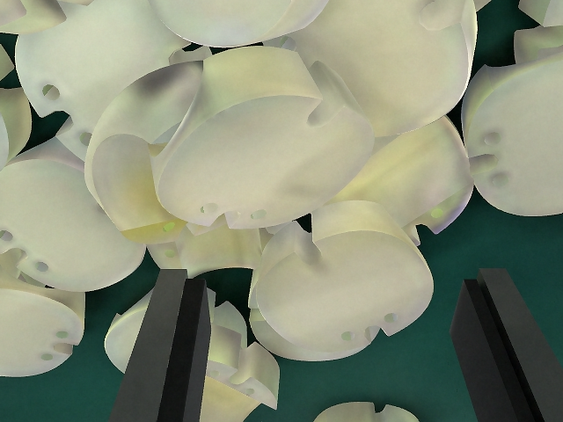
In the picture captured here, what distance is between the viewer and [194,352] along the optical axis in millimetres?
74

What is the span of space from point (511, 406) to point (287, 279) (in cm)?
3.6

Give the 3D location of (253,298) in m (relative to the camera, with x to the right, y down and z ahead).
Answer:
(-0.005, 0.016, 0.100)

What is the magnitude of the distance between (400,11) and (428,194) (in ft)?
0.115

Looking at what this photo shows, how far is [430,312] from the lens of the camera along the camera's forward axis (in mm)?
115

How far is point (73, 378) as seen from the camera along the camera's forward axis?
0.420 feet

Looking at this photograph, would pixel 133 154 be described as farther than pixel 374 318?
No

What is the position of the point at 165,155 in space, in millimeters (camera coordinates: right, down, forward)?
(-13, -6, 61)

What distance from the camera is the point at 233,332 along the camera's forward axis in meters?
0.104

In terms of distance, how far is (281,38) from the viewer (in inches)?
2.83

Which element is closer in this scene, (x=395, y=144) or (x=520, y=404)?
(x=520, y=404)

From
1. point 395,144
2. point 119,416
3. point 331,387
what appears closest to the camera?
point 119,416

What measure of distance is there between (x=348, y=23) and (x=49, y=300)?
0.071 meters

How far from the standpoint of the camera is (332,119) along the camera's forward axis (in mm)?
64

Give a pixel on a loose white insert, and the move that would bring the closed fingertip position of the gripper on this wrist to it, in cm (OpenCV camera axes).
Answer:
[295, 283], offset (-0.6, -0.3, -0.2)

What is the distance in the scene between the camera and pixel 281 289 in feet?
0.286

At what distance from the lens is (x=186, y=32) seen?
6.4 cm

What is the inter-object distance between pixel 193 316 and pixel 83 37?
0.040m
